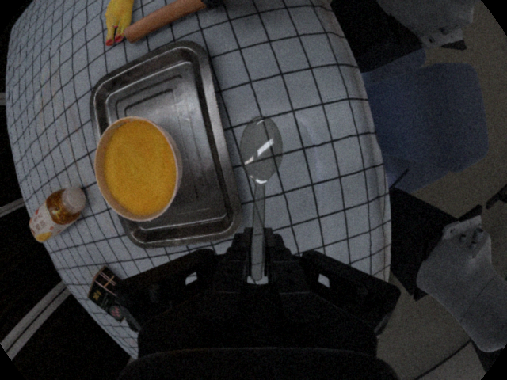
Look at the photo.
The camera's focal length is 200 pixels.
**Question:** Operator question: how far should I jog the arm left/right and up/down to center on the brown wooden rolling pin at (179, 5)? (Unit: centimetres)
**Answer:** left: 9.7 / up: 26.3

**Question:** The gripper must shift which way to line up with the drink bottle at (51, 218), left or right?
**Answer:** left

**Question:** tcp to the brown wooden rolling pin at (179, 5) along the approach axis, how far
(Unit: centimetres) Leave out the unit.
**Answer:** 6.4

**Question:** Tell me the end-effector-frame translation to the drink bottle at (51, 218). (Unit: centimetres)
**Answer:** left: 33.1 / down: 1.7 / forward: 5.2

